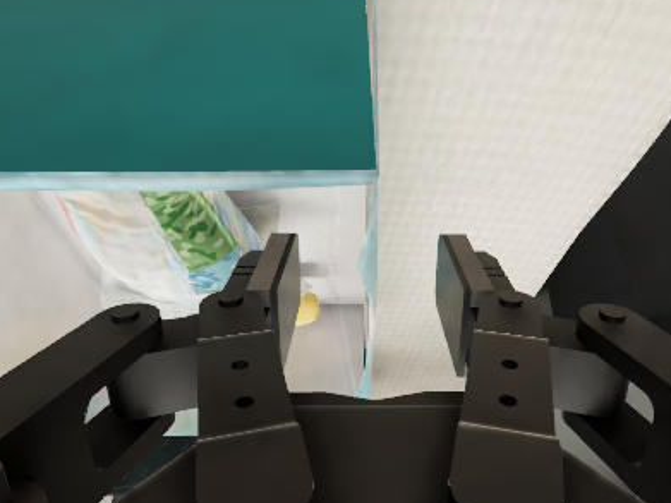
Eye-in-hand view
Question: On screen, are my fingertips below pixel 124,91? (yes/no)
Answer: Yes

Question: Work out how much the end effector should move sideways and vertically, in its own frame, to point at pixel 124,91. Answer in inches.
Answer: 2.9 in left, 1.7 in up

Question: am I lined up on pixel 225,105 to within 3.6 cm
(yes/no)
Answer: No

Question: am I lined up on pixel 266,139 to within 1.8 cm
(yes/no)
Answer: No

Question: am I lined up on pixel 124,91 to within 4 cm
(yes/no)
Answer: No

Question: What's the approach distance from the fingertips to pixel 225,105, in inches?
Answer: 1.5 in

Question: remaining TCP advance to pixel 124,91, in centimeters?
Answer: 4.3 cm

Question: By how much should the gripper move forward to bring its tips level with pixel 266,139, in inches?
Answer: 1.0 in

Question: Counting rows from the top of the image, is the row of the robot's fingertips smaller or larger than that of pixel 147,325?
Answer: Smaller

